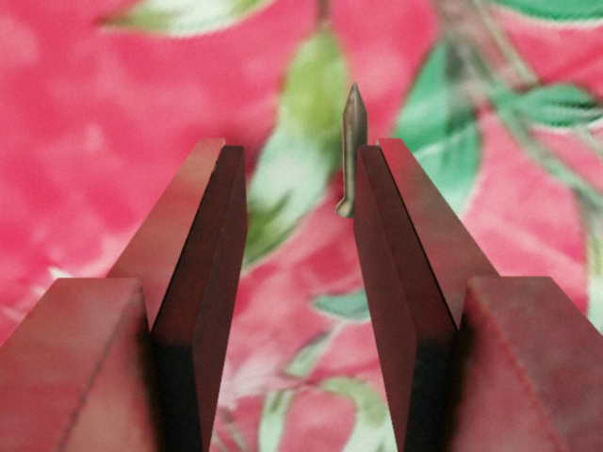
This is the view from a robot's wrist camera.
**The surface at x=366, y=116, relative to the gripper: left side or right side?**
Right.

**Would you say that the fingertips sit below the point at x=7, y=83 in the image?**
Yes.

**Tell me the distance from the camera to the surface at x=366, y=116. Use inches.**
3.8 inches.

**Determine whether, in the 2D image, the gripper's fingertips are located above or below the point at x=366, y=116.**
Below.

